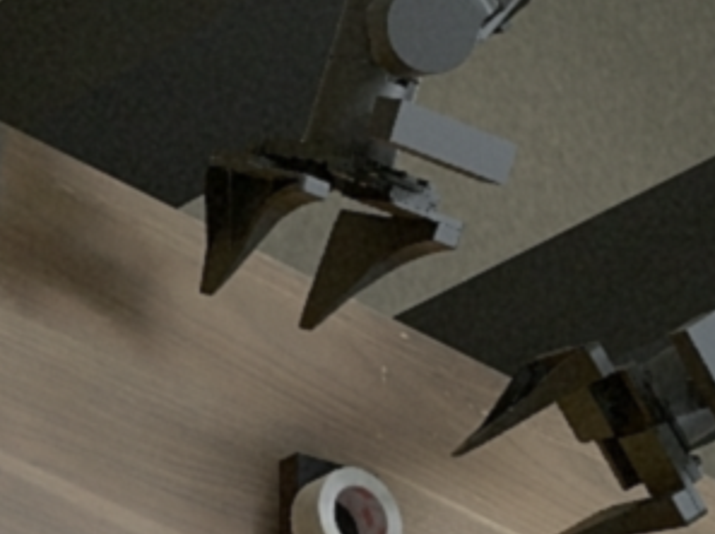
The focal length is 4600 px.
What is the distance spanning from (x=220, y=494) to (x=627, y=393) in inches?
10.24

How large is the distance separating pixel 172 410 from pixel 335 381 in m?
0.141

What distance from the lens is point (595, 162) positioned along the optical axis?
447.2cm

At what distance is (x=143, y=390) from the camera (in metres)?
2.829

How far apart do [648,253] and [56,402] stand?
0.820m

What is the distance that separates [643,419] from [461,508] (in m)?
0.216

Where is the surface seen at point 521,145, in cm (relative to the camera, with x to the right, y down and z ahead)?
(15.7, -11.6, 441.2)

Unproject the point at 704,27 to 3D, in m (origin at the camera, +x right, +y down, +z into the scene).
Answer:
(0.349, -0.241, 4.642)

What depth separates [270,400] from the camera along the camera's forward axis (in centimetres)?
289.4

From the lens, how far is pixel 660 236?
3.485 m

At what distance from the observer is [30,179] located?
2827 millimetres

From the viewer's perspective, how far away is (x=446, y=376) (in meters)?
3.001

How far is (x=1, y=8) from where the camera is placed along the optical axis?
11.061 feet

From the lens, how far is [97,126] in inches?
127.88

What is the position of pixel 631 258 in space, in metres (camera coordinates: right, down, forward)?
(0.209, -0.006, 3.504)

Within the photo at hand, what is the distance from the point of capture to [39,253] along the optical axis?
110.71 inches
